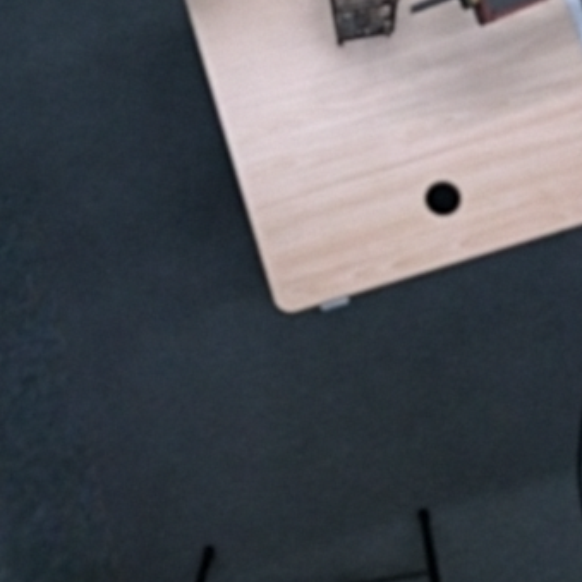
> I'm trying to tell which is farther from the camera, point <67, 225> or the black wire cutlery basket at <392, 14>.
point <67, 225>
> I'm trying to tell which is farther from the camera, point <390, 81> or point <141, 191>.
point <141, 191>
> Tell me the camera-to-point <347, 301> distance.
198 cm
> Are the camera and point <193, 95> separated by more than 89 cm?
yes
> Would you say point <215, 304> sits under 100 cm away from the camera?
no
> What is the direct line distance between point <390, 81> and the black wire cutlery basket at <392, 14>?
11 cm
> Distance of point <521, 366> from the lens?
197 cm
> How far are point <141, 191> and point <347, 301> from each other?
47 cm
